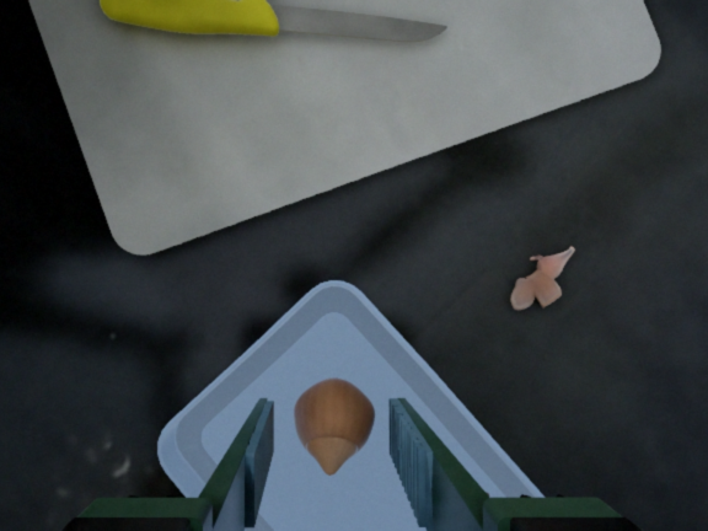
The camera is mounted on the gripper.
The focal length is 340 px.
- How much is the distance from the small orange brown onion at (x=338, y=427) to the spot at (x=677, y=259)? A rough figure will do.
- Taking depth into account, the small orange brown onion at (x=338, y=427) and the spot at (x=677, y=259) are 20cm apart.
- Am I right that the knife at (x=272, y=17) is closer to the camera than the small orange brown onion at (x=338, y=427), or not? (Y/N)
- N
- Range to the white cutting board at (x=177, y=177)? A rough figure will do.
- Looking through the camera, the white cutting board at (x=177, y=177) is about 17cm away.
